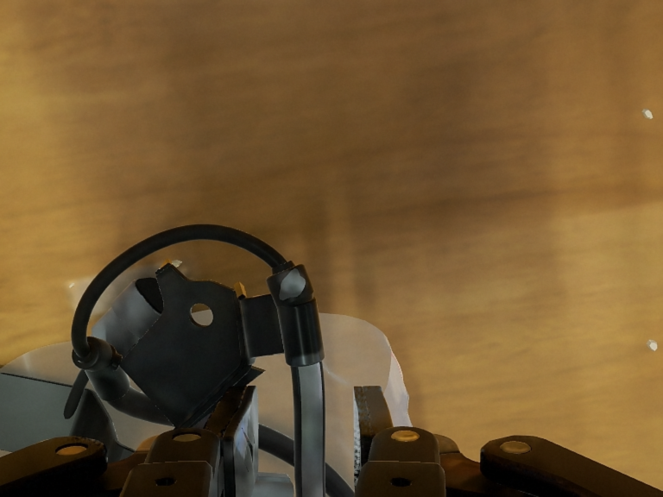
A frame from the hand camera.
1. Depth to the black cable assembly seen at (170, 371), please.
(1) 3 centimeters
(2) 11 centimeters
(3) 20 centimeters
(4) 6 centimeters
3
2. Which of these two is further from the camera: the spot at (96, 492), the spot at (254, 215)?
(1) the spot at (96, 492)
(2) the spot at (254, 215)
2
3. Of the spot at (424, 461) and the spot at (127, 346), which has the smaller depth?
(1) the spot at (424, 461)
(2) the spot at (127, 346)
1
4. How far does the camera sit from the spot at (67, 168)?
(1) 6 centimeters
(2) 22 centimeters
(3) 11 centimeters
(4) 3 centimeters
2
5. Determine the distance from the spot at (445, 334) to the spot at (127, 346).
(1) 19 centimeters
(2) 10 centimeters
2
